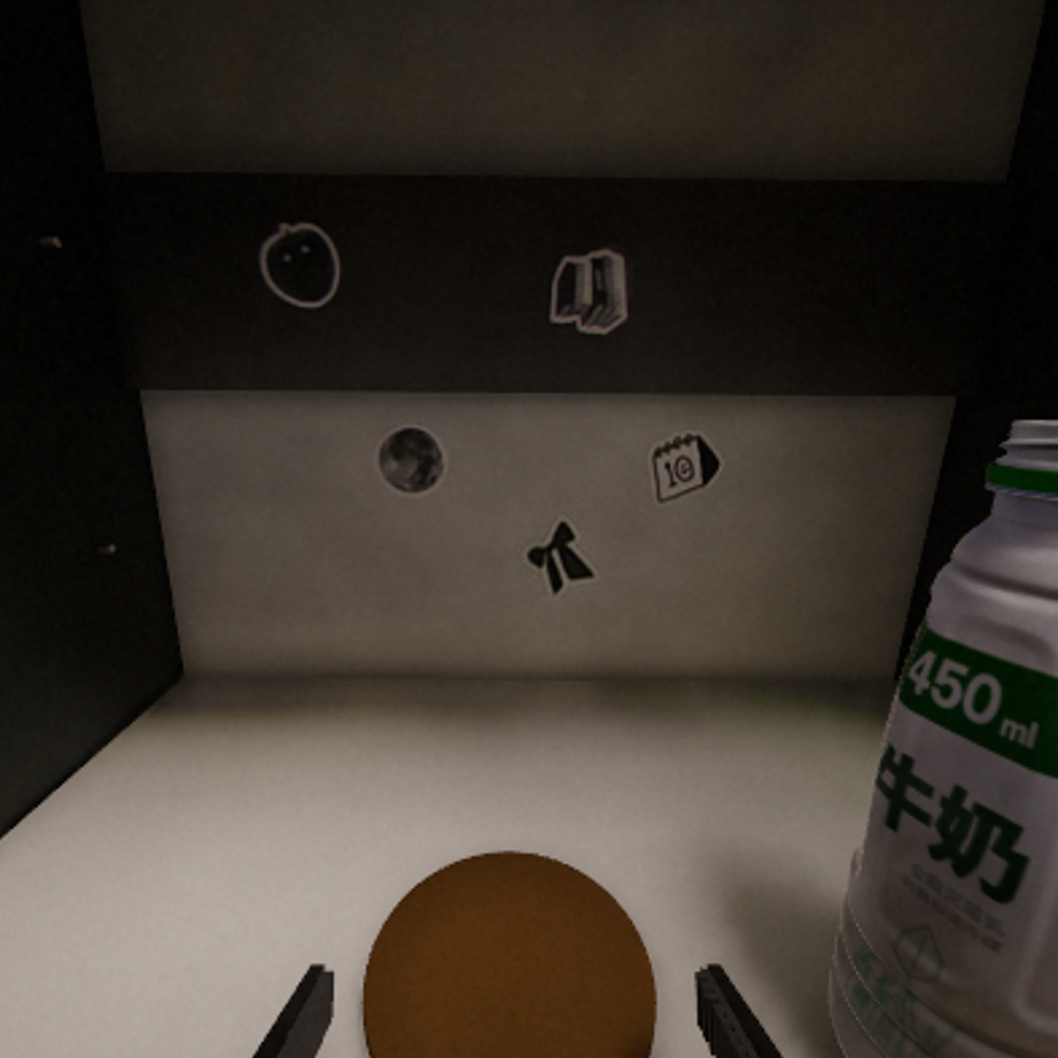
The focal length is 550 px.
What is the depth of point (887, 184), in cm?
29.9
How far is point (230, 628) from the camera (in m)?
0.378
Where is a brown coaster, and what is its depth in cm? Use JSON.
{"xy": [440, 1013], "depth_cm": 17.2}
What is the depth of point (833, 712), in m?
0.351
